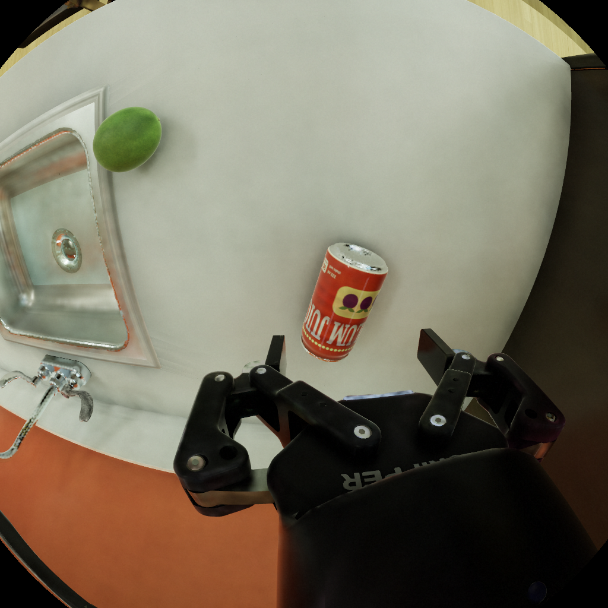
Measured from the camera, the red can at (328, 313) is 23 centimetres away.
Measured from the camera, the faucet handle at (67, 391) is 29 centimetres away.
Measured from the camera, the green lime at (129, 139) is 14 centimetres away.
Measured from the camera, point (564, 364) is 21 centimetres away.
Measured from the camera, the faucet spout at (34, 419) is 24 centimetres away.
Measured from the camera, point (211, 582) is 19 centimetres away.
